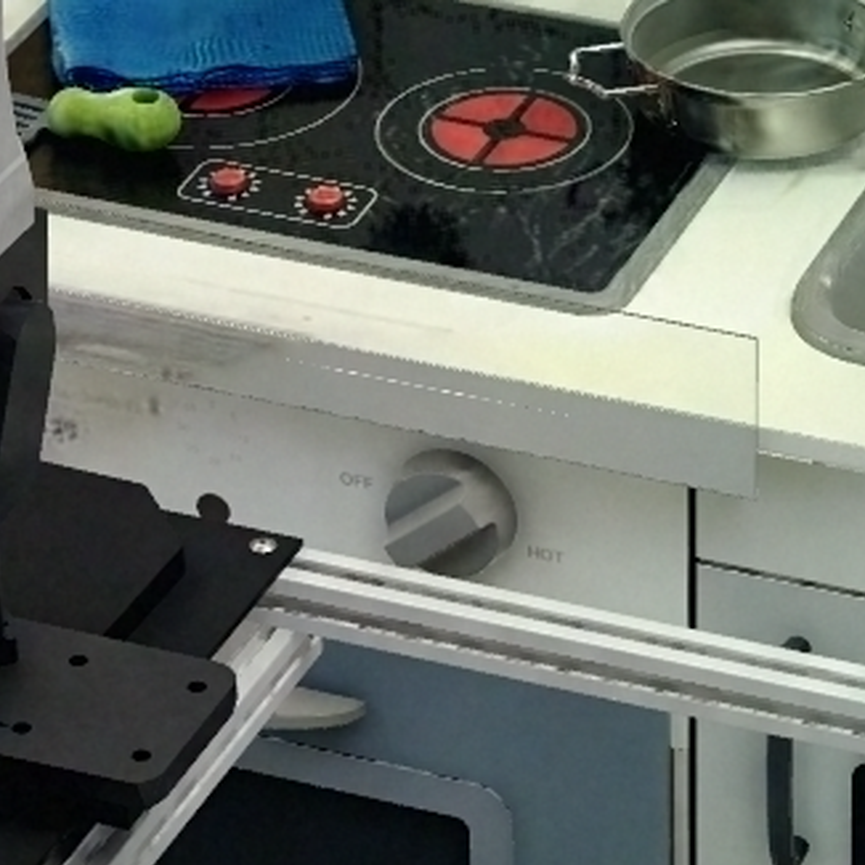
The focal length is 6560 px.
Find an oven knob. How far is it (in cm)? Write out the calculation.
Position in the image: (455, 494)
Opposite edges: (385, 513), (517, 513)
Size in the image = 517 − 385 = 132 px
True size ≈ 4.6 cm
Depth = focal length × true size / size in the image = 6560 × 4.6 / 132 = 228.6 cm
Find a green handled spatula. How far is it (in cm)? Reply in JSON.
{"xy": [120, 110], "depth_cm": 231.2}
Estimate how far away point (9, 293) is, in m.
1.97
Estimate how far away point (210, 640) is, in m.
2.07
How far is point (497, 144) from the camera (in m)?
2.32
